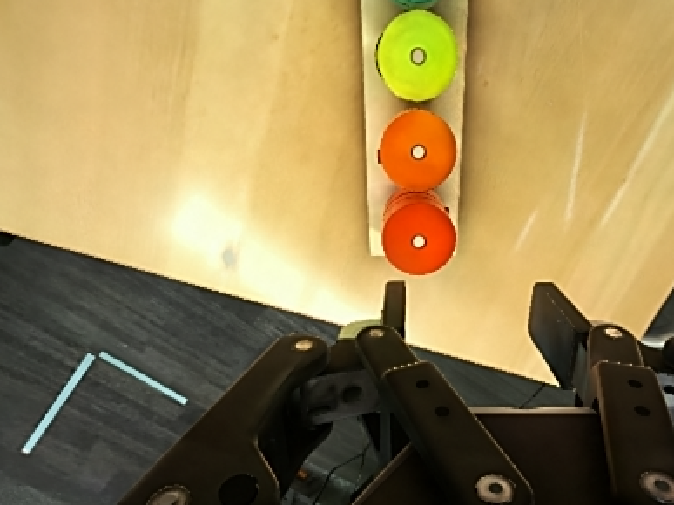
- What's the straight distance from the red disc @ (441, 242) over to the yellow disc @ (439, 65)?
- Around 8.2cm
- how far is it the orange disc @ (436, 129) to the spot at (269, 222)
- Around 12.5cm
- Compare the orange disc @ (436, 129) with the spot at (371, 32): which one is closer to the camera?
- The orange disc @ (436, 129)
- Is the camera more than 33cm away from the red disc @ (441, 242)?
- No
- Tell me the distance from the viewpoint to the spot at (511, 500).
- Around 5.4cm
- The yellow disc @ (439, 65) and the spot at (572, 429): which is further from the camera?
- The yellow disc @ (439, 65)
